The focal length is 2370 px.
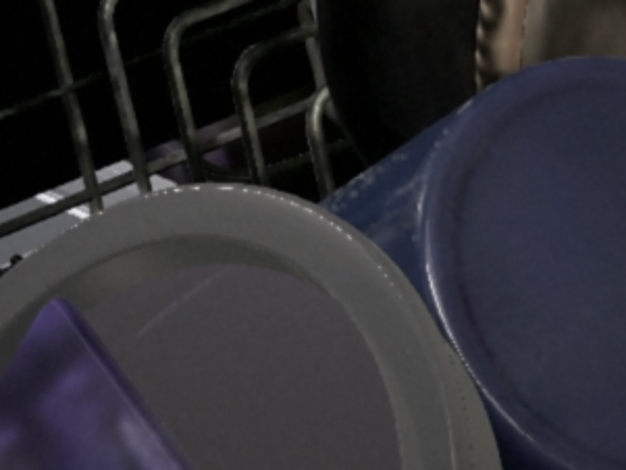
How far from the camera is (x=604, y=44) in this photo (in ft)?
1.100

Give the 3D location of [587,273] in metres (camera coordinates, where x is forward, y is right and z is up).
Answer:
(0.272, 0.032, -0.004)

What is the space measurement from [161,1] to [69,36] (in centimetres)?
2.4

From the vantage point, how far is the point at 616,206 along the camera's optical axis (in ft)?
0.910

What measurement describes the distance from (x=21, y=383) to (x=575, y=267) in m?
0.066

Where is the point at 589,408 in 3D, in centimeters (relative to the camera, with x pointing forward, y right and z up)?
(26.6, 3.1, -2.0)

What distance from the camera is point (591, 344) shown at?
26.9 centimetres

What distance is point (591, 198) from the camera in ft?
0.907

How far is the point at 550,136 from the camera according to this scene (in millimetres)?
278

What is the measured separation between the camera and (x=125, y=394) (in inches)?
10.55

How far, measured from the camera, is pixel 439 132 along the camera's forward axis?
0.276 metres

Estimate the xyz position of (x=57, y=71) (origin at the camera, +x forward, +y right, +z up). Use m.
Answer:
(0.506, -0.054, 0.035)

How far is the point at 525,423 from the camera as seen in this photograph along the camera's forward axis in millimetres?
261

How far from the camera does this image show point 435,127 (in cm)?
28.1
